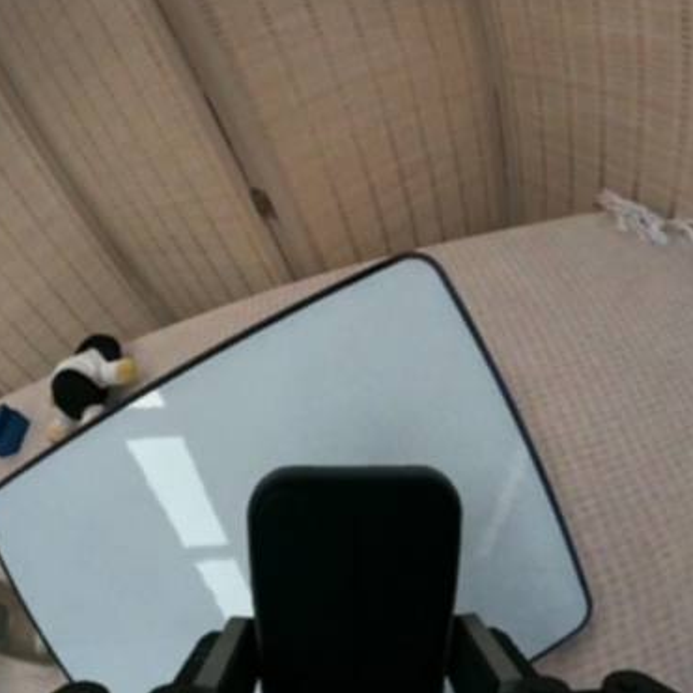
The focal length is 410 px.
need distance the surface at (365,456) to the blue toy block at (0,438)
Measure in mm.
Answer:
610 millimetres.
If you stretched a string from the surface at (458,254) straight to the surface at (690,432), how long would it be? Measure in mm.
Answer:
317 millimetres.
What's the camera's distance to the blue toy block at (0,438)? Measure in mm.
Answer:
458 millimetres.
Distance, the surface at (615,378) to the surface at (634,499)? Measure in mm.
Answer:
110 millimetres.
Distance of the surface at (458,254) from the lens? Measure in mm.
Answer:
470 millimetres.
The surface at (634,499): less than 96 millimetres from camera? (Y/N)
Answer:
N.
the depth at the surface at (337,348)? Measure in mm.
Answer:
182 millimetres.
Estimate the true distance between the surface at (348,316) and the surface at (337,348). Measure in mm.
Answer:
15 millimetres.
